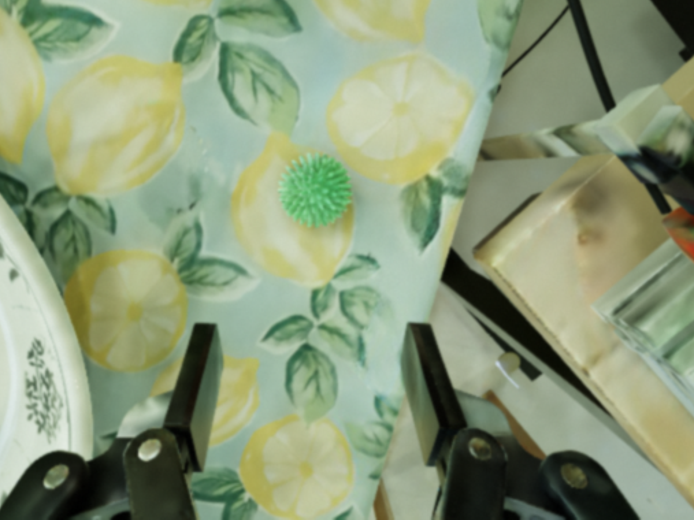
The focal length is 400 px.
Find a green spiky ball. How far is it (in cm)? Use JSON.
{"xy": [327, 179], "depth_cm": 19.9}
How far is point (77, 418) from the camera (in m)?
0.180
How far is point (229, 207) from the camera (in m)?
0.233
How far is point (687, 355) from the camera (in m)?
0.204
